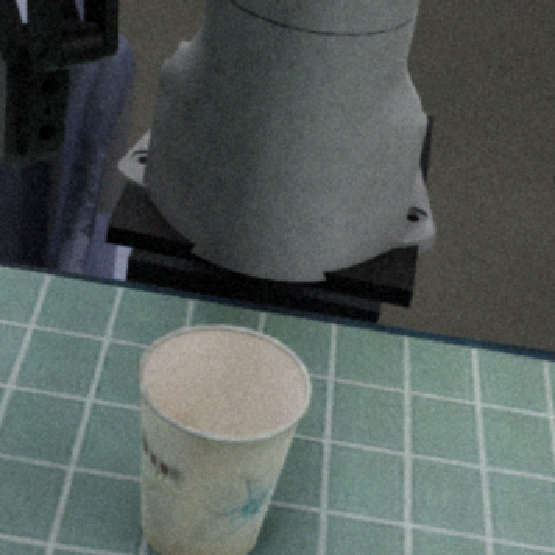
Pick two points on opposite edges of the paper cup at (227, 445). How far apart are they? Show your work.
Actual size ≈ 6.1 cm
Opposite edges: (142, 449), (289, 443)
Size in pixels = sqrt((289 - 142)^2 + (449 - 443)^2) = 147 px
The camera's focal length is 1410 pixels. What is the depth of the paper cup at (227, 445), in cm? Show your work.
Distance = focal length * actual size / size in pixels = 1410 * 6.1 / 147 = 58.5 cm
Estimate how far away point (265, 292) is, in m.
0.765
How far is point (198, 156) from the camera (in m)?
0.752
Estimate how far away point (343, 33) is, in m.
0.690
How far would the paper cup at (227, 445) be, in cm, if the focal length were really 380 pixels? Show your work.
Distance = focal length * actual size / size in pixels = 380 * 6.1 / 147 = 15.8 cm
